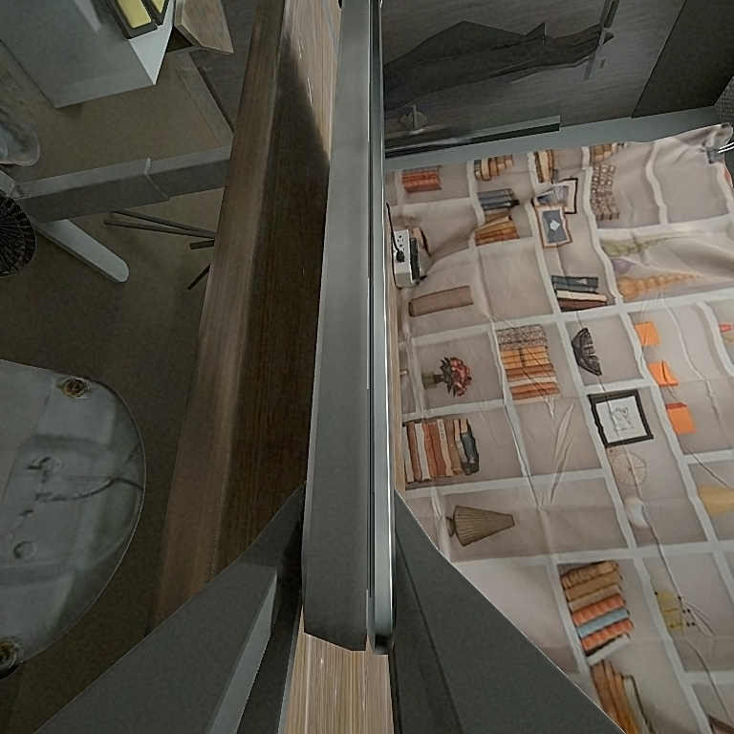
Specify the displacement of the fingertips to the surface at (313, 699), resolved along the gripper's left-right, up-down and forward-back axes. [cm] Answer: left by 2.4; down by 18.6; forward by 3.4
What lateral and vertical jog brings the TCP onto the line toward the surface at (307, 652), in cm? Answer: left by 2.7; down by 15.7
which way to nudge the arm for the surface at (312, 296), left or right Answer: left
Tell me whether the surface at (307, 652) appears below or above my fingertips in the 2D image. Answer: Below.
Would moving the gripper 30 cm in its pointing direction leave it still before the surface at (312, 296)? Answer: No.
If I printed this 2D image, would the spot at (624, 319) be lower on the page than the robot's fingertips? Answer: No.
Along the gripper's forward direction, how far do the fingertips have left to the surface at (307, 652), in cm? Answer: 4.4
